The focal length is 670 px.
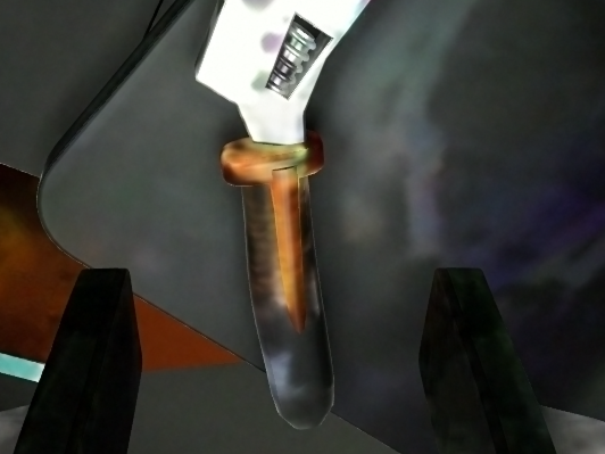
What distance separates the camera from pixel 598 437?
0.080 metres

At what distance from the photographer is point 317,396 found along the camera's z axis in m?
0.219

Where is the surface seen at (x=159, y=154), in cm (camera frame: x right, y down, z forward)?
(-3.9, -2.0, 18.0)

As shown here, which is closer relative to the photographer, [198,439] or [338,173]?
[338,173]

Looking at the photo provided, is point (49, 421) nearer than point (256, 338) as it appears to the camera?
Yes

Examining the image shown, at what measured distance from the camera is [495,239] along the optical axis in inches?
8.56

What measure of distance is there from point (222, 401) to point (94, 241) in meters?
1.178

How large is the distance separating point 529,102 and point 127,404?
0.144 metres

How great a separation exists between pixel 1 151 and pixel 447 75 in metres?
0.127

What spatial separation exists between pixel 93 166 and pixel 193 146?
27 millimetres

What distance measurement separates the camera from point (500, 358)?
3.39 inches

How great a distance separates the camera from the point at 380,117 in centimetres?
18.7

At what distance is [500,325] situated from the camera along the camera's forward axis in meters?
0.091

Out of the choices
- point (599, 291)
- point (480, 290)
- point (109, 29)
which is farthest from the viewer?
point (599, 291)

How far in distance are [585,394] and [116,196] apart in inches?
7.75

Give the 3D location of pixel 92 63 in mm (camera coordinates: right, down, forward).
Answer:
(-57, -44, 179)

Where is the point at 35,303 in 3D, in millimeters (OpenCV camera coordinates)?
(-444, 127, 1094)

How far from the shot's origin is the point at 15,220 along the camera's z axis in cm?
100.4

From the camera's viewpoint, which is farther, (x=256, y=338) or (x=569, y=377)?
(x=569, y=377)

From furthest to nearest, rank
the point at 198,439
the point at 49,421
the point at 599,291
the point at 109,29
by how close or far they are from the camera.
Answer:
the point at 198,439, the point at 599,291, the point at 109,29, the point at 49,421

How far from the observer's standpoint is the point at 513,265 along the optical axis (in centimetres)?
22.5

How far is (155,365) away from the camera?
1.217 meters

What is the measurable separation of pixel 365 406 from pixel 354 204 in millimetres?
89
